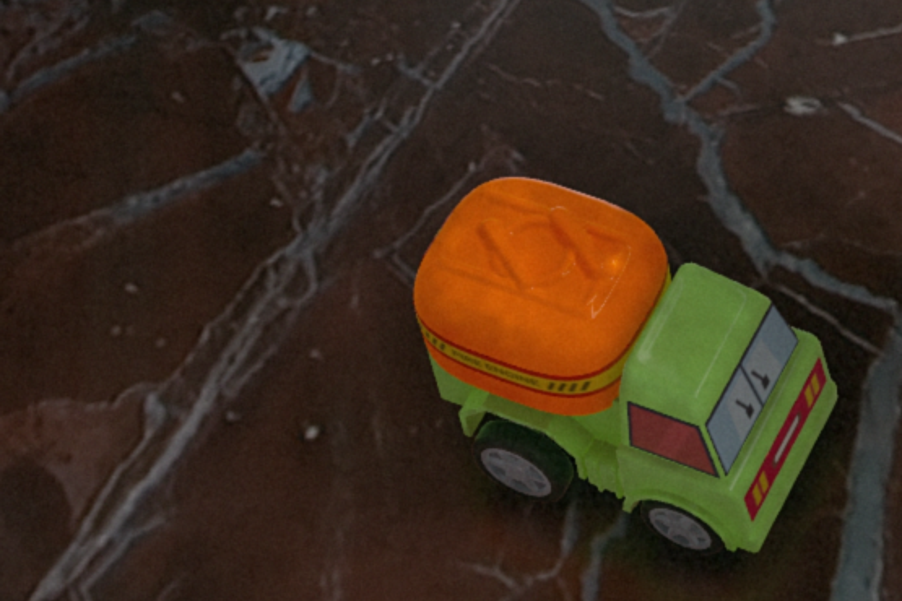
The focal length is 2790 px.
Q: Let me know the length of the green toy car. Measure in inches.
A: 2.1 inches
